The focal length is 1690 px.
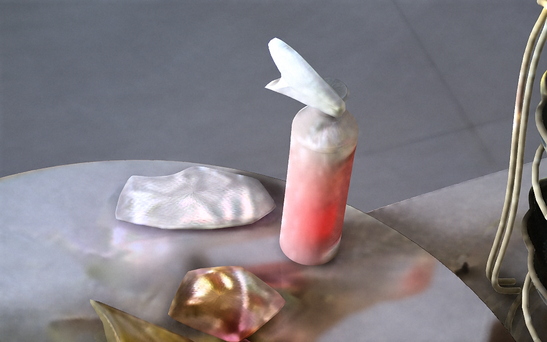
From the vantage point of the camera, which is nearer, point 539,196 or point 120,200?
point 539,196

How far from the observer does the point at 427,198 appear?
1559mm

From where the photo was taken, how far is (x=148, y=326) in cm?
137.3

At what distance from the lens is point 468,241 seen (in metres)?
1.525

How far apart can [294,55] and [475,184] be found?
0.321 meters

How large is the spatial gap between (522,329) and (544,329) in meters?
0.019

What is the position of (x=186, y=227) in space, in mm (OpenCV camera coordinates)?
(-75, 48, 1454)

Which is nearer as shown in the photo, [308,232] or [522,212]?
[308,232]

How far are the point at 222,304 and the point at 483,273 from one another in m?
0.256

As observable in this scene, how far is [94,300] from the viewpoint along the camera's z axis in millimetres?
1381

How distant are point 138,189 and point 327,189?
0.193 m

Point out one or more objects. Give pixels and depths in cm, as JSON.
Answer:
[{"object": "crumpled white packet", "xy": [196, 199], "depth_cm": 146.7}, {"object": "spray bottle", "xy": [317, 224], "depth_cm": 140.2}]

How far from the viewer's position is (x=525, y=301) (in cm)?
142.9

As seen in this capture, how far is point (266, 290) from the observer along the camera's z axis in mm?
1403

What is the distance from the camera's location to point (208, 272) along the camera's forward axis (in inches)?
55.58

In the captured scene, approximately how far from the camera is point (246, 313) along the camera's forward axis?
4.536 ft

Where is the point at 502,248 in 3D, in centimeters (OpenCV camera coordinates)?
(19.3, 6.5, 142.4)

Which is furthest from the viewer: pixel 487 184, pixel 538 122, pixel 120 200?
pixel 487 184
